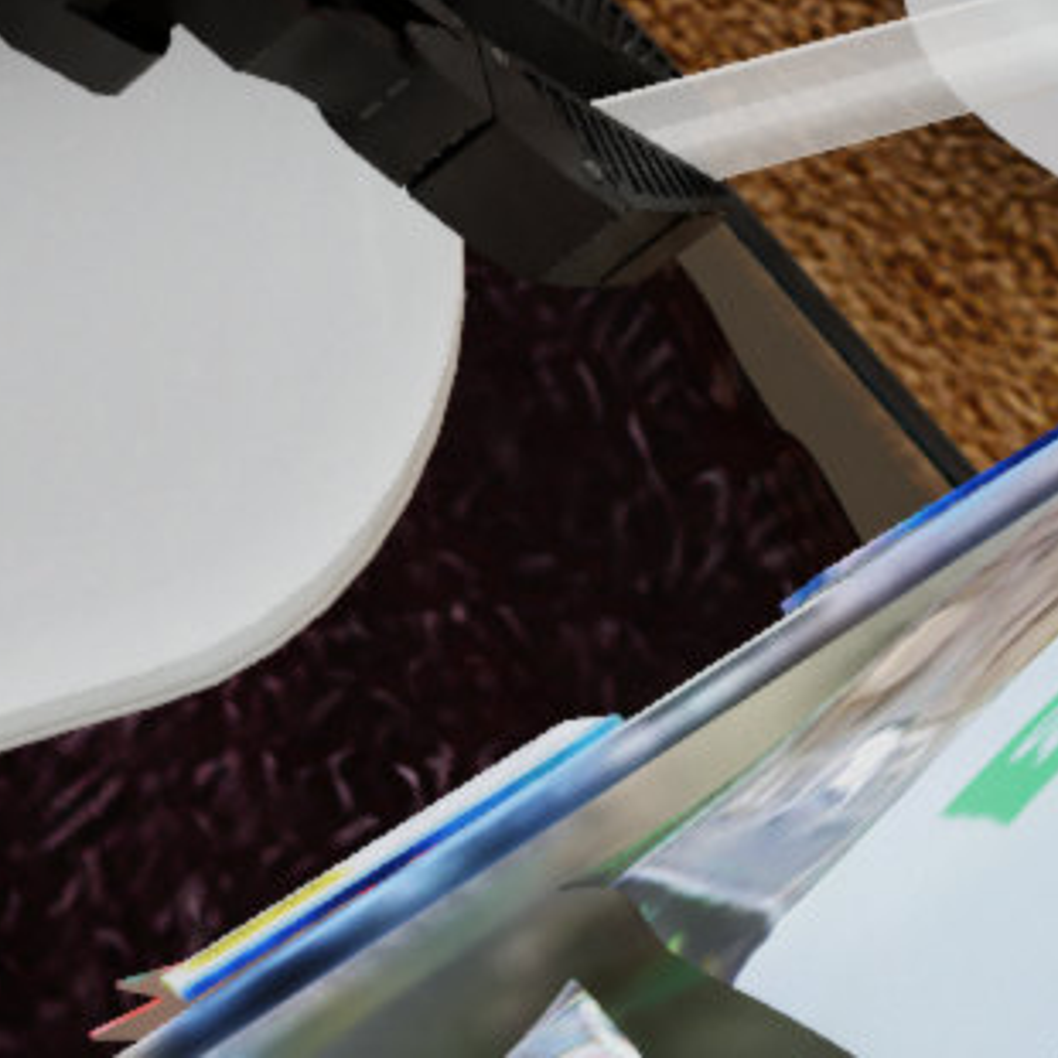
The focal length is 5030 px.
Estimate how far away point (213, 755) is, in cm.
122.4
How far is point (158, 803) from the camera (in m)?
1.220
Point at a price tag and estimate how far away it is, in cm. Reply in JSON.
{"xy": [226, 957], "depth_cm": 65.3}
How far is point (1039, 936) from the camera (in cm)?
50.9
